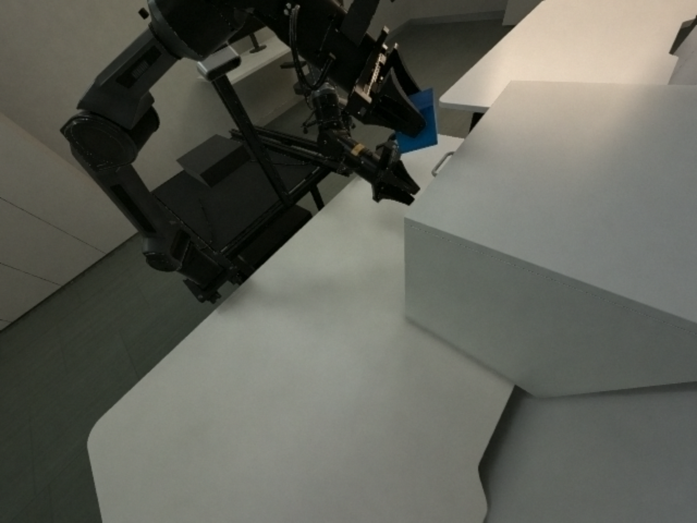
The camera depth at the blue block @ (420, 142) is 28.9 cm.
Pixel (590, 177) has a depth from the camera of 23.1 cm.
Looking through the camera, pixel (595, 19) is about 117.0 cm away.
The distance separating the blue block @ (420, 142) and pixel (628, 49) is roughly 147.4 cm.
The z-distance from the camera to pixel (681, 305) is 15.6 cm.
Compared with pixel (158, 10), pixel (628, 49) is farther from the lens by 73.7 cm.
Out of pixel (647, 441) and pixel (270, 450), the one further from the camera is pixel (270, 450).
